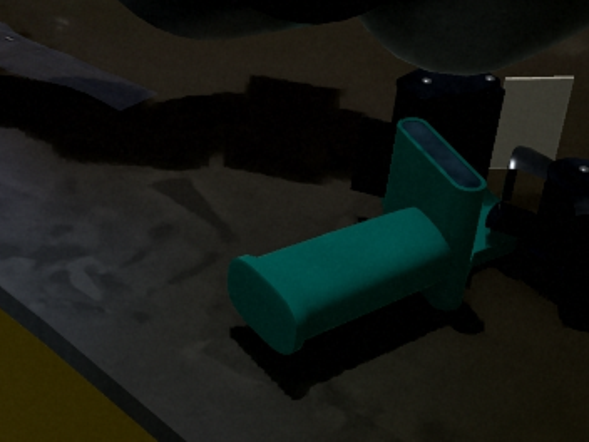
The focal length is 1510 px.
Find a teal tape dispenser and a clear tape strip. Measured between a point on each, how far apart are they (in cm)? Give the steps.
Teal tape dispenser: at (447, 118), depth ≈ 79.0 cm
Clear tape strip: at (29, 56), depth ≈ 94.4 cm
Offset in the image plane ≈ 22.9 cm
Depth offset = 94.4 − 79.0 = 15.4 cm
Total distance = √(offset in the image plane² + depth offset²) = √(22.9² + 15.4²) = 27.6 cm
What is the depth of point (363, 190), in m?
0.804
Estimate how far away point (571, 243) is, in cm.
72.6
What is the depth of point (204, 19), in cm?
40.8
